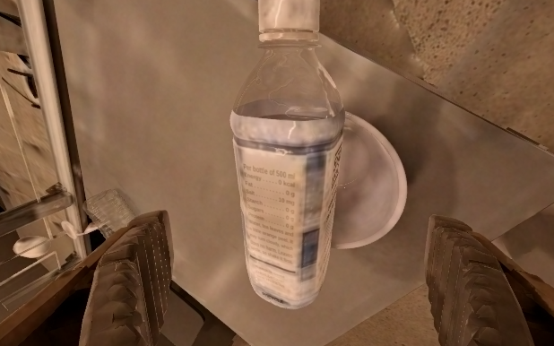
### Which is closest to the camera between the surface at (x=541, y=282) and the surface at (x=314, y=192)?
The surface at (x=541, y=282)

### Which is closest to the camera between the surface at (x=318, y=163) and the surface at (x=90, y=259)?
The surface at (x=90, y=259)

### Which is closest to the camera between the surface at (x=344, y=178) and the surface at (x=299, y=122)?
The surface at (x=299, y=122)

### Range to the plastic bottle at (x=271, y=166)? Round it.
About 11 cm

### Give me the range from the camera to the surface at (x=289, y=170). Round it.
About 11 cm

